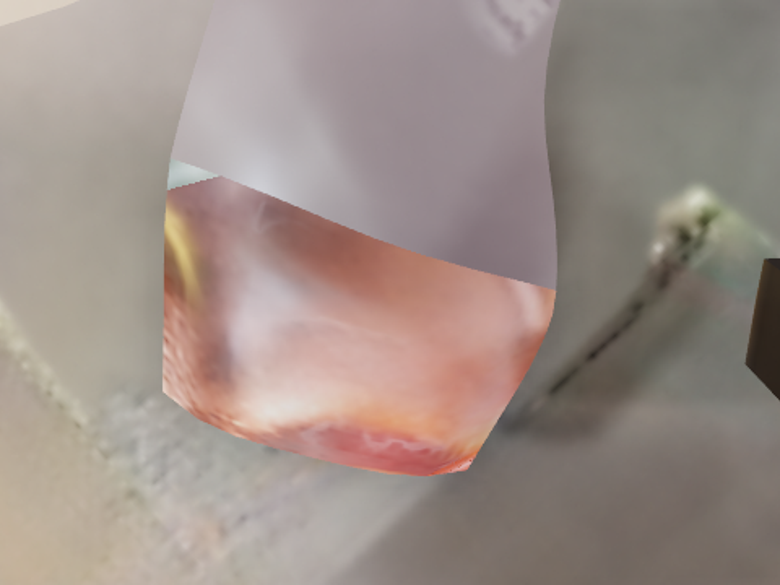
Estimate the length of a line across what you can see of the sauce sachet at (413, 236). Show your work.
Physical size ≈ 6.9 cm
Edges: (164, 234), (555, 238)
Apparent size = sqrt((555 - 164)^2 + (238 - 234)^2) = 391 px
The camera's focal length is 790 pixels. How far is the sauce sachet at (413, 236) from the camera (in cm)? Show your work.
Depth = focal length * physical size / apparent size = 790 * 6.9 / 391 = 13.9 cm
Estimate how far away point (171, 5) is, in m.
0.175
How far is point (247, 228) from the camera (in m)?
0.132
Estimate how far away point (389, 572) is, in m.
0.171
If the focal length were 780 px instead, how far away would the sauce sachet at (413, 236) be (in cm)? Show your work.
Depth = focal length * physical size / apparent size = 780 * 6.9 / 391 = 13.8 cm
